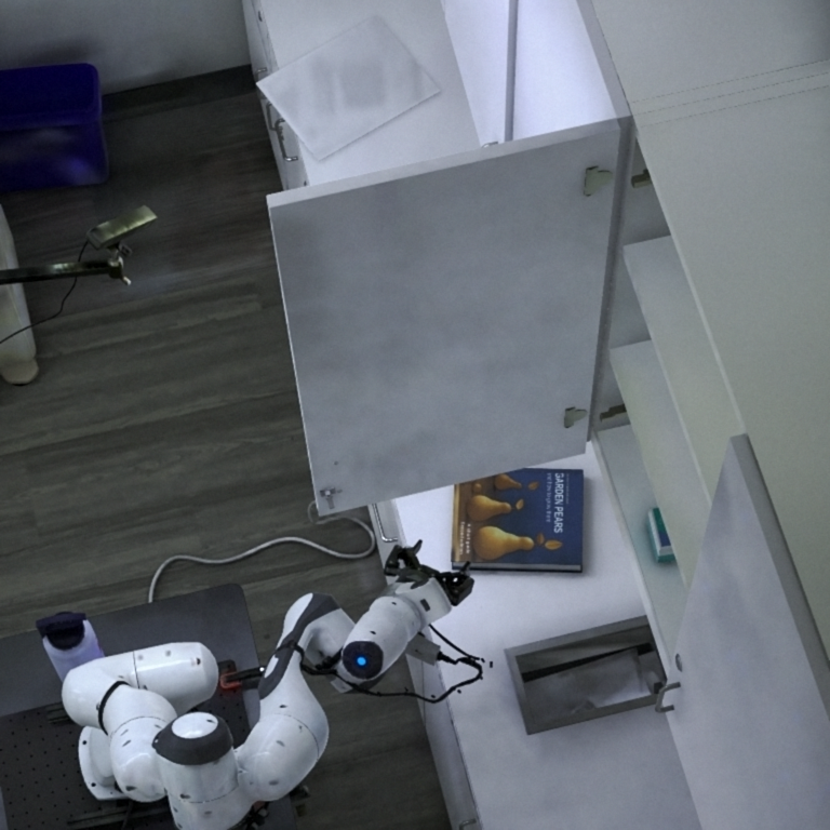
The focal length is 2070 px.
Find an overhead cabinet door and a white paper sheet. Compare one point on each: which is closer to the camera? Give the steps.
Overhead cabinet door: pixel (403, 300), depth ≈ 276.7 cm
White paper sheet: pixel (369, 93), depth ≈ 424.6 cm
Comparison: 276.7 < 424.6
Answer: overhead cabinet door
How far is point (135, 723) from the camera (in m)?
3.19
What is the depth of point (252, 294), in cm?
504.5
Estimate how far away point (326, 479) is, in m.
3.19
